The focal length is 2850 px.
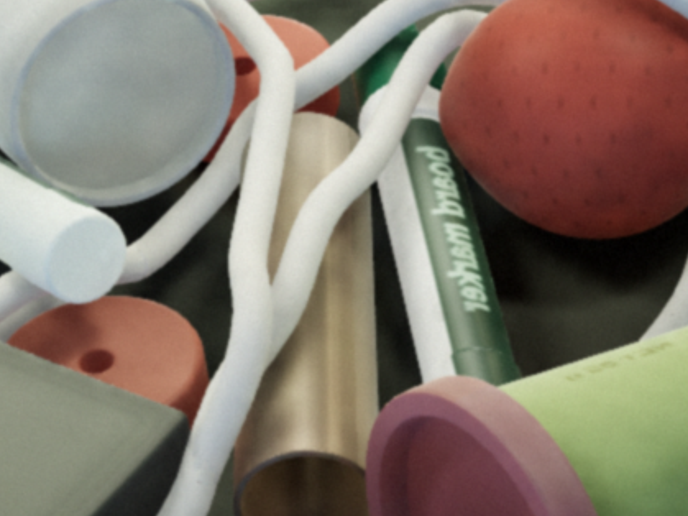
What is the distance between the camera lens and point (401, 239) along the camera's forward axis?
19.45 inches

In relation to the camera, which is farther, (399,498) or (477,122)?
(477,122)

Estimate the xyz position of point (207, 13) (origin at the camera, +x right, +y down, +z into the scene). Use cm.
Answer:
(-2.4, -4.3, 50.0)

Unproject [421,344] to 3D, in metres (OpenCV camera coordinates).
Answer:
(0.013, 0.014, 0.474)

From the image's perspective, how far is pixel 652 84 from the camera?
481mm

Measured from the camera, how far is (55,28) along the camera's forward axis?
19.19 inches

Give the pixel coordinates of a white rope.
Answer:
(255, 308)

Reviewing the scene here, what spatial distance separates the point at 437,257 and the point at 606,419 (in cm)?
8.1

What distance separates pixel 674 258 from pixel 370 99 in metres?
0.064

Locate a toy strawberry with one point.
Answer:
(580, 66)

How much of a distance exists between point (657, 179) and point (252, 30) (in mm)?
86

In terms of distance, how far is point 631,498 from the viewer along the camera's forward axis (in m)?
0.405

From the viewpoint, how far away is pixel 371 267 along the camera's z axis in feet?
1.606

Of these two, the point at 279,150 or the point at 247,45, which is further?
the point at 247,45

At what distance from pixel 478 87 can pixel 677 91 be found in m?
0.034

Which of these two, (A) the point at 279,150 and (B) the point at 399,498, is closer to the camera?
(B) the point at 399,498

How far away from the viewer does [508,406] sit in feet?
1.317

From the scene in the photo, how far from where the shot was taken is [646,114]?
48.1 centimetres

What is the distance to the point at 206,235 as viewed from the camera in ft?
1.717
